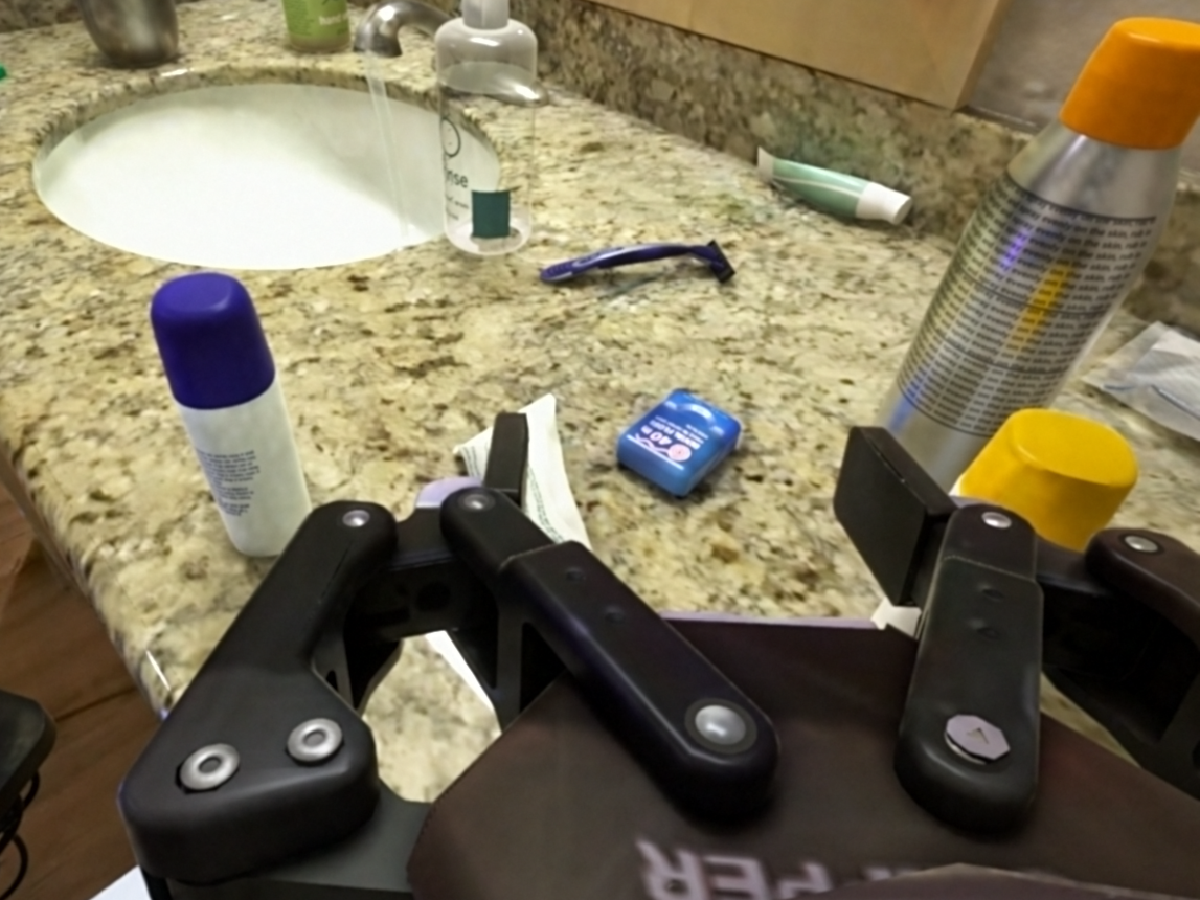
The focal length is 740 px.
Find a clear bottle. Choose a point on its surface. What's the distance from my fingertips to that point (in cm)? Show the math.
Where the fingertips would meet: pixel (678, 442), depth: about 17.0 cm
Clear bottle: pixel (479, 197), depth: about 45.3 cm
Ahead = object depth - fingertip depth = 45.3 - 17.0 = 28.3 cm
Right of the fingertips: about -6.5 cm
Down from the fingertips: about -15.9 cm
Straight-line distance = sqrt(ahead^2 + right^2 + down^2) = sqrt(28.3^2 + (-6.5)^2 + (-15.9)^2) = 33.1 cm
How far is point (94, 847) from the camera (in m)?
0.988
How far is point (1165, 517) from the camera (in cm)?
33.6
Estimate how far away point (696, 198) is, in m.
0.554
